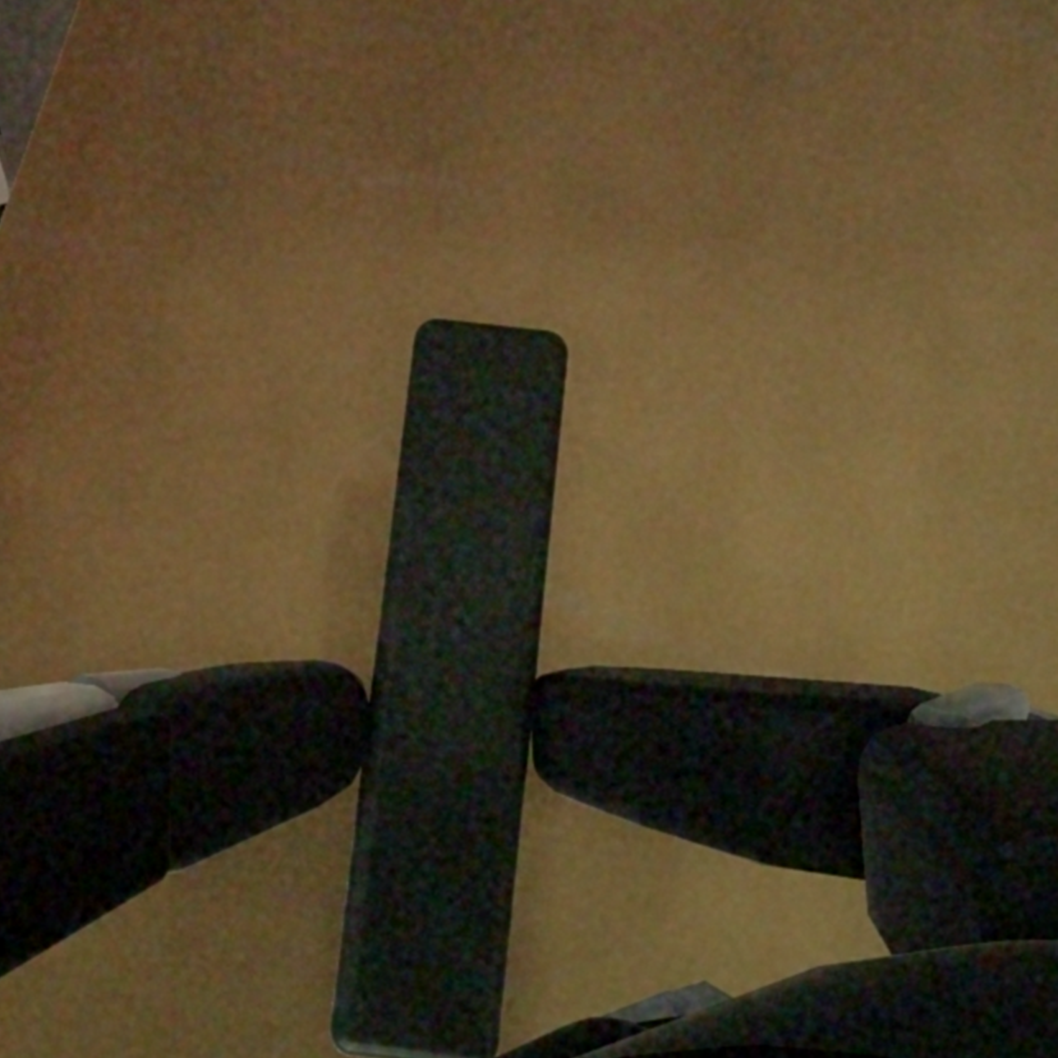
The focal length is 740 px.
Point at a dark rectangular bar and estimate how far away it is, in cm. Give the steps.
Location: (501, 510)
Edge pixels: (371, 684), (532, 702)
Size in pixels = sqrt((532 - 371)^2 + (702 - 684)^2) = 162 px
True size ≈ 1.9 cm
Depth = focal length * true size / size in pixels = 740 * 1.9 / 162 = 8.7 cm
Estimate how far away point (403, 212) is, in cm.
17.8
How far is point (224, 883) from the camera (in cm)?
13.9
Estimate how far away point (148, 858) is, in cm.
6.3
